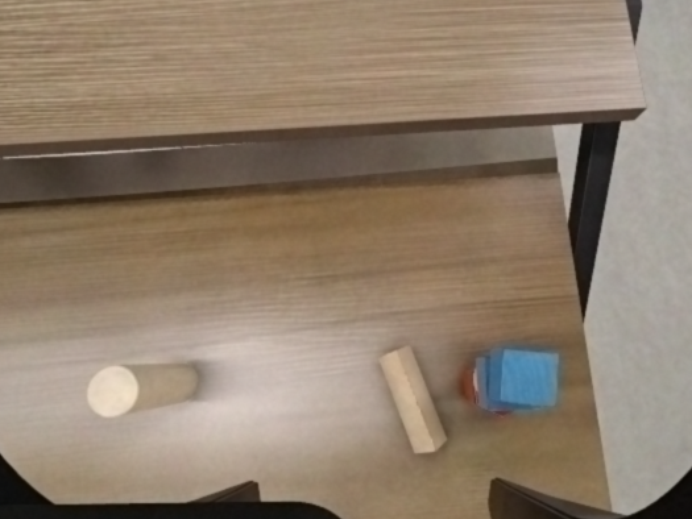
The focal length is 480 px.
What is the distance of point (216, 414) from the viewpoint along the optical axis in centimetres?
37.3

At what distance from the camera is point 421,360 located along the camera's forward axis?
14.56 inches

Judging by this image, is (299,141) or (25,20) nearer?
(25,20)

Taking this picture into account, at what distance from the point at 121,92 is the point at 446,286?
25.0 cm

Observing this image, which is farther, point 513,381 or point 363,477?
point 363,477

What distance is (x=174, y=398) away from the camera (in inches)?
13.53

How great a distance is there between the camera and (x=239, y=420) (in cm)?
37.1

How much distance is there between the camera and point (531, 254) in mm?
380

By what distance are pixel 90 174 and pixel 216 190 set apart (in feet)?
0.332

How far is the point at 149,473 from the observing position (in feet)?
1.208

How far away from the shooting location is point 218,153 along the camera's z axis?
416mm

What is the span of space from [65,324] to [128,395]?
0.460 ft

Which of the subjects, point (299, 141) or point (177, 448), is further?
point (299, 141)

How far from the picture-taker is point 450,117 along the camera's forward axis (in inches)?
10.50

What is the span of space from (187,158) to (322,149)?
0.109m

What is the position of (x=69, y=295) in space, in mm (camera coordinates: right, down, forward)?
(-209, 28, 400)

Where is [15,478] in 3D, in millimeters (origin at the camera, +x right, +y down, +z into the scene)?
(-38, 25, 61)
